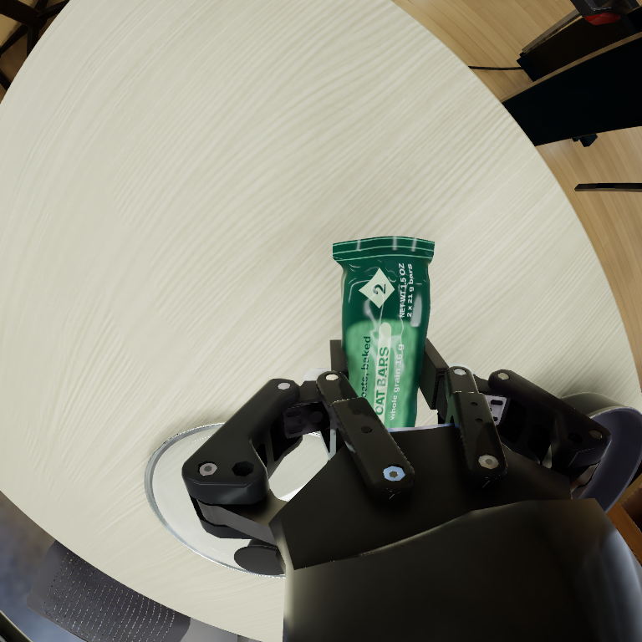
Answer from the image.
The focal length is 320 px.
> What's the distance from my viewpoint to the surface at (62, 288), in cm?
22.3 cm
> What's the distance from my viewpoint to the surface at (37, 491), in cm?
32.6 cm
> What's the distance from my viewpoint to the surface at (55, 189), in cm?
19.4 cm
